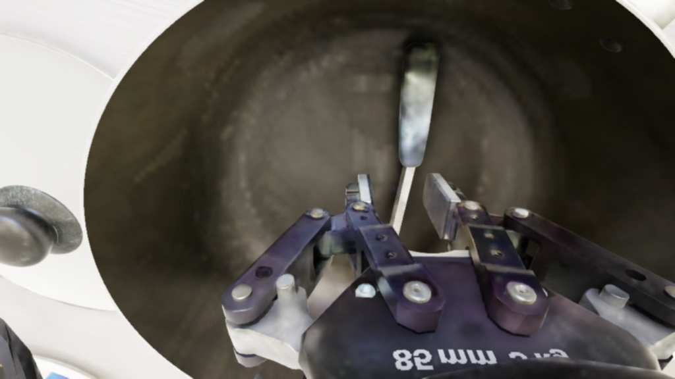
**how far away is the utensil located at (423, 54) from the camera in this shot**
Roughly 0.154 metres.

**The spot at (619, 170) — depth?**
Roughly 0.126 metres.

**How far does the spot at (21, 369) lie from the point of view of this shot?**
Roughly 0.067 metres.

**Could you estimate how far the spot at (57, 224) is from the camera?**
Roughly 0.196 metres.

